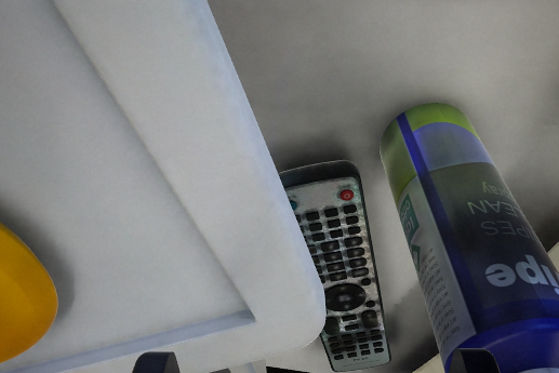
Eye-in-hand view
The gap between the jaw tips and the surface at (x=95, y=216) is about 7 cm.
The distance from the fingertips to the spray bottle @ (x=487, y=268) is 9 cm.
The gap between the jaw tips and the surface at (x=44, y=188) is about 8 cm.
